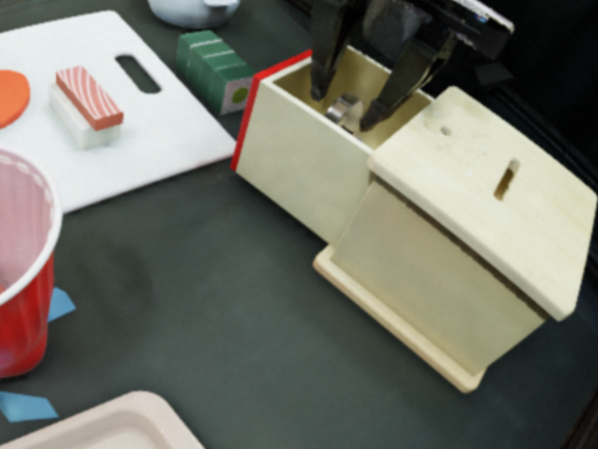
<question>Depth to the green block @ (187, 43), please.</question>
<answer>That's 0.431 metres.</answer>
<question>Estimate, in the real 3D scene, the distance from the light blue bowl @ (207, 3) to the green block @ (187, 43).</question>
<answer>Best guess: 0.077 metres.</answer>
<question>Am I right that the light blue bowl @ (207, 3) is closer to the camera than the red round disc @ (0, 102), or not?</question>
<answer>no</answer>
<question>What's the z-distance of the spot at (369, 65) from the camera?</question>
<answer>Approximately 0.377 metres.</answer>
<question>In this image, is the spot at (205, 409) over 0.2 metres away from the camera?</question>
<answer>yes</answer>
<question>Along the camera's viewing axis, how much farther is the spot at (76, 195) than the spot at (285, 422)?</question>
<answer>My estimate is 0.049 metres.</answer>
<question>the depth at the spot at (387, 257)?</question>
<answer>Roughly 0.310 metres.</answer>
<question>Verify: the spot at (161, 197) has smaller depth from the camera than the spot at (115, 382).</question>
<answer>no</answer>
